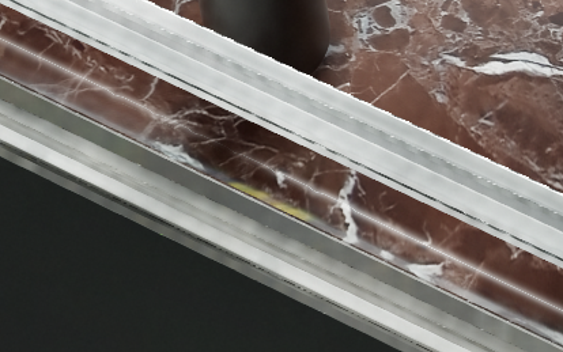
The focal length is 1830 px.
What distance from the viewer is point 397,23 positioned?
1428 millimetres

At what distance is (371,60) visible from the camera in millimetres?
1420

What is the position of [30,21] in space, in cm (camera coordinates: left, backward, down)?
(19.6, -144.8, -12.1)

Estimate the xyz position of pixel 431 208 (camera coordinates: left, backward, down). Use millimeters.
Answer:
(-113, -1383, 25)

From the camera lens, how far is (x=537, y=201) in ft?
3.189

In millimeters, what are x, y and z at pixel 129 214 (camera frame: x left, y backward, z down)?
(121, -1482, 30)

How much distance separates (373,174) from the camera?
100.4 cm

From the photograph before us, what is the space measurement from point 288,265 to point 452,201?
0.434 metres

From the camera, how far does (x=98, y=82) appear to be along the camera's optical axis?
1.430 m

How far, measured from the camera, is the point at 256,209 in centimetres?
147.6

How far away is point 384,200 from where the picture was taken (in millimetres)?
1388

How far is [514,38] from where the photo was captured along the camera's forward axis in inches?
55.81

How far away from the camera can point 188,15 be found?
144.1cm
